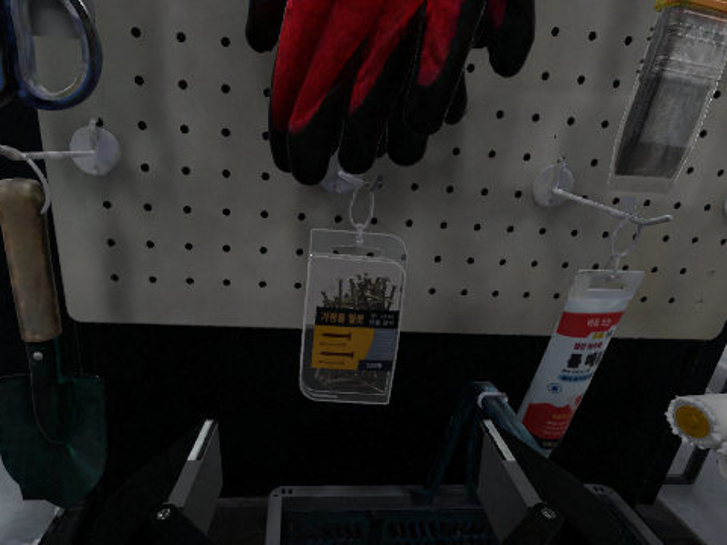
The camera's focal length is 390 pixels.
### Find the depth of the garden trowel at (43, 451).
9.4 inches

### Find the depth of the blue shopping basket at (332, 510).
12.8 inches

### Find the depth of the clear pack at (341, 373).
10.2 inches

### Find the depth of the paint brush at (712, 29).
8.9 inches

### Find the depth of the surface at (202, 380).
16.0 inches

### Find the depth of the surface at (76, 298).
11.7 inches

